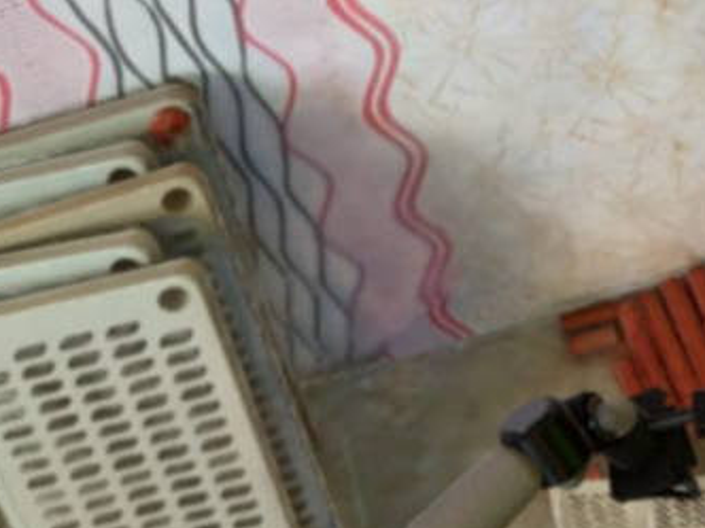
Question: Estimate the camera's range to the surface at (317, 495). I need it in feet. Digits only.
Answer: 5.3

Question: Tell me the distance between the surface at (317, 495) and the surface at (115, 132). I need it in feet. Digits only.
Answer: 1.5

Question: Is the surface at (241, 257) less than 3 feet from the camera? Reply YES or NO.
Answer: NO

